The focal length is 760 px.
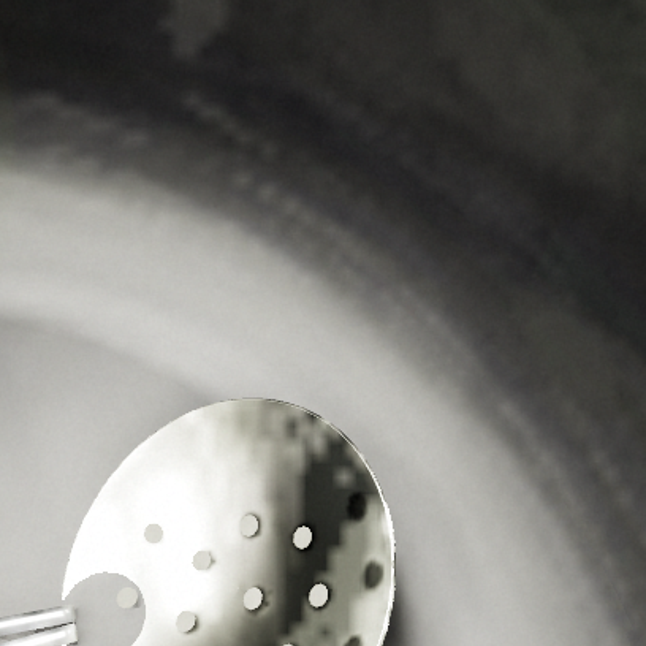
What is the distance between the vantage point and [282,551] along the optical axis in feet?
0.336

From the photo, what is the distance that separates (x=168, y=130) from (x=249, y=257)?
24 mm

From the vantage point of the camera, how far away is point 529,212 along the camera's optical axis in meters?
0.097

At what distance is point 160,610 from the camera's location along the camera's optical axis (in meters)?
0.105

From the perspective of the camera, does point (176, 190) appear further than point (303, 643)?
Yes

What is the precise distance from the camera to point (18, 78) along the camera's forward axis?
0.425 feet

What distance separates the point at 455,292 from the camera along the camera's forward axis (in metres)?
0.114

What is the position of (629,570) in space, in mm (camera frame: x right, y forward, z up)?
(40, 97, -33)

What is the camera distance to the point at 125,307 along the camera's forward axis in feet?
0.434

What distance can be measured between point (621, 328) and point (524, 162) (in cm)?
2.3

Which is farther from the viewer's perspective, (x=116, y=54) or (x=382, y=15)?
(x=116, y=54)

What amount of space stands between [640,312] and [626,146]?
0.77 inches

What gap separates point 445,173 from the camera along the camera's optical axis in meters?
0.104

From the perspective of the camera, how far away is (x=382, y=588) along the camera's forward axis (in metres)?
0.088

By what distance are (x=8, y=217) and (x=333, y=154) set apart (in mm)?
60

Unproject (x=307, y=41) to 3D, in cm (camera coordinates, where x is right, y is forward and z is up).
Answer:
(-0.2, 10.6, 3.8)
